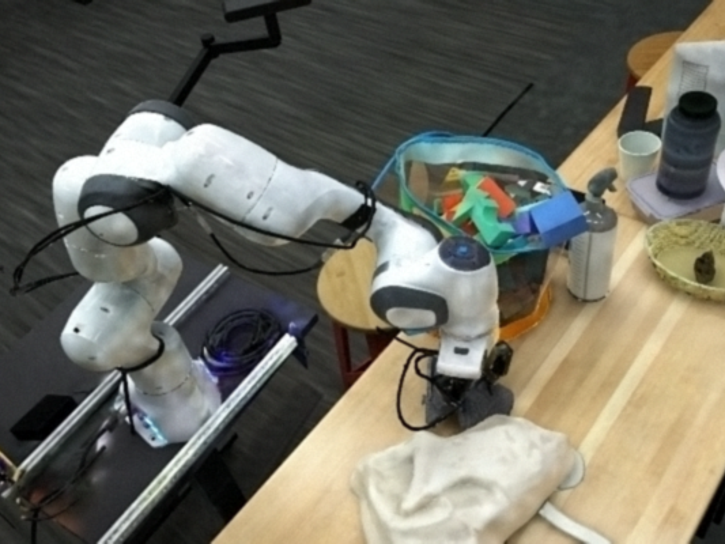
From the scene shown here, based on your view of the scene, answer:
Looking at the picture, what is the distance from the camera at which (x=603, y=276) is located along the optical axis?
1.361 meters

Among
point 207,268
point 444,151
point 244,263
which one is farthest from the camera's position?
point 244,263

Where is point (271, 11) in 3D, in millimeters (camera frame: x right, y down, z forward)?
(-178, -510, 1458)

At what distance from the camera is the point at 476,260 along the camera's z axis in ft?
3.223

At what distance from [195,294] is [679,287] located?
1.001 metres

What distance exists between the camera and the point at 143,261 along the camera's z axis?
1.125 metres

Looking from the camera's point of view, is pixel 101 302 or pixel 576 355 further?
pixel 576 355

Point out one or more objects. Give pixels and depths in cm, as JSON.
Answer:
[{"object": "white cloth bag", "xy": [503, 468], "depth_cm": 107.7}, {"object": "white cup", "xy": [635, 159], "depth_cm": 155.7}, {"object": "woven container", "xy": [673, 264], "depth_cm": 143.8}, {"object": "dark water bottle", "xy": [679, 148], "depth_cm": 138.4}, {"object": "spray bottle", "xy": [581, 278], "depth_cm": 136.9}, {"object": "blue toy block", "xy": [554, 214], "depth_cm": 119.7}]

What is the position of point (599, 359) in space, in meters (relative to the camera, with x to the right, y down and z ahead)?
(0.421, 0.156, 1.314)

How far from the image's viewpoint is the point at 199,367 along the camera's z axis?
1.423 meters

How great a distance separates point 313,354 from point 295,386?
14.8 centimetres

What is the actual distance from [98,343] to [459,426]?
0.599 m

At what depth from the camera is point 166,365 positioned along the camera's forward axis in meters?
1.289

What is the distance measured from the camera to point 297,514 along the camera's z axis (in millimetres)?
1194

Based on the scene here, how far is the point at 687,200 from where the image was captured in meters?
1.475

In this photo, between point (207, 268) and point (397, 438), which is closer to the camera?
point (397, 438)

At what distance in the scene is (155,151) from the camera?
93.4cm

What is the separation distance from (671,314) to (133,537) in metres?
1.043
